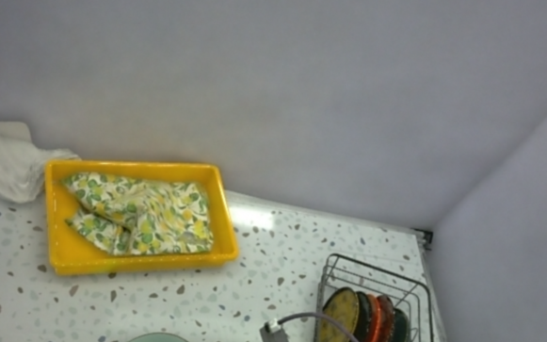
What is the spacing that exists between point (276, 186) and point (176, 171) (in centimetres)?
24.3

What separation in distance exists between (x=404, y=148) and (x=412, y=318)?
1.319 feet

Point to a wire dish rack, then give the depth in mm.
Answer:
(320, 306), 1170 mm

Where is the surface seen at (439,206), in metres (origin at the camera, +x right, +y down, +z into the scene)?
(0.424, 0.092, 1.511)

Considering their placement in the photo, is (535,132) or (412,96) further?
(535,132)

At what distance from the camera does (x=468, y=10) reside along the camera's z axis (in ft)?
3.449

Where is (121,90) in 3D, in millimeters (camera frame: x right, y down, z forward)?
(-296, -156, 1163)

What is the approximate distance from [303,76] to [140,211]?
0.419 metres

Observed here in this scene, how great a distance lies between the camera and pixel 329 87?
1.177 metres

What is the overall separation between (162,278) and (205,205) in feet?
0.636

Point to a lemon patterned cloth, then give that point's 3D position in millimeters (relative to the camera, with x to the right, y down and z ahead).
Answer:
(154, 217), at (-240, 93, 1197)

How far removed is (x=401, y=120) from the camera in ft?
4.128

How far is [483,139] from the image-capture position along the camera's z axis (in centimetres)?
131.9

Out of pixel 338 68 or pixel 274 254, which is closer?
pixel 338 68

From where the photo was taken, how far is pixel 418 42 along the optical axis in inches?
43.35

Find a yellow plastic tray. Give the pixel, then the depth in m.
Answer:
(73, 252), 1.169 m

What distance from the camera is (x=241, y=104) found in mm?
1207

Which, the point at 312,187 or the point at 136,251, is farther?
the point at 312,187

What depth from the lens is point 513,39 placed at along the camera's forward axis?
1.104 m

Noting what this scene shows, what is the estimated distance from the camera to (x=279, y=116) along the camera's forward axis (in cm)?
123.7
